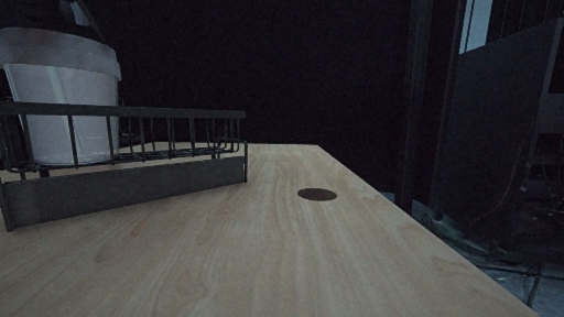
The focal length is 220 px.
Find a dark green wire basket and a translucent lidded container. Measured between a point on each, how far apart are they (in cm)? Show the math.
Dark green wire basket: pixel (50, 197), depth ≈ 19.4 cm
Translucent lidded container: pixel (82, 91), depth ≈ 19.9 cm
Difference across the image ≈ 9.7 cm
Depth difference = 19.9 - 19.4 = 0.5 cm
Distance = √(difference across the image² + depth difference²) = √(9.7² + 0.5²) = 9.7 cm
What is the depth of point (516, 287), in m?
0.955
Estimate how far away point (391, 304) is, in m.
0.116
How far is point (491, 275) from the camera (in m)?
1.028
